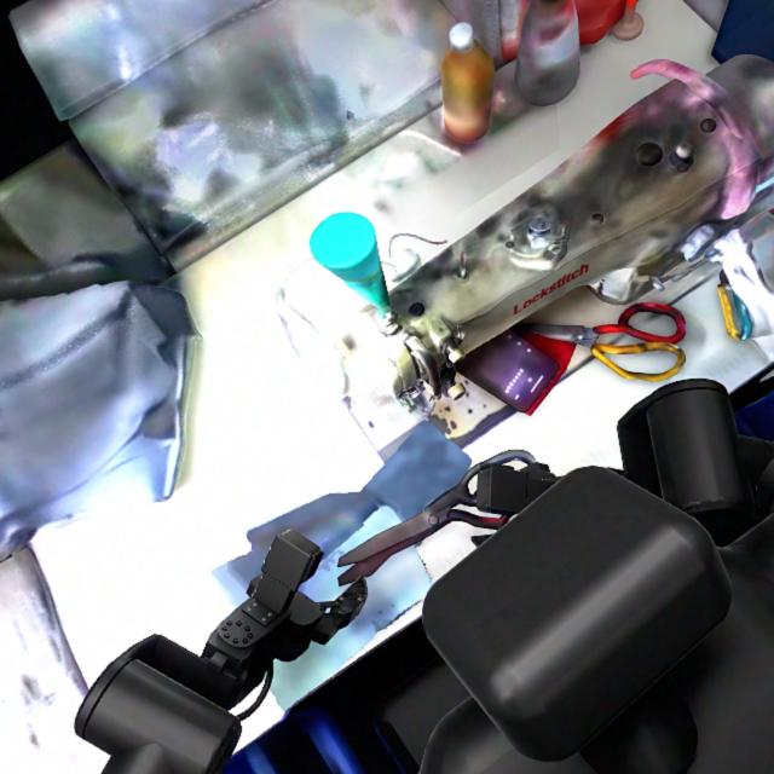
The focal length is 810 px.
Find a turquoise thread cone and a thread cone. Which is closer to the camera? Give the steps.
Turquoise thread cone: pixel (359, 263), depth ≈ 73.9 cm
Thread cone: pixel (542, 56), depth ≈ 115.7 cm
Depths: 73.9 < 115.7
Answer: turquoise thread cone
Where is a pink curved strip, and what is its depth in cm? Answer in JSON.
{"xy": [729, 107], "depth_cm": 93.7}
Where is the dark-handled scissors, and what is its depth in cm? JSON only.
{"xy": [408, 529], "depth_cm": 102.7}
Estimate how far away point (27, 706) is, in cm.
105.8
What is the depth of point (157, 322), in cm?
119.1
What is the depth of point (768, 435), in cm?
119.6
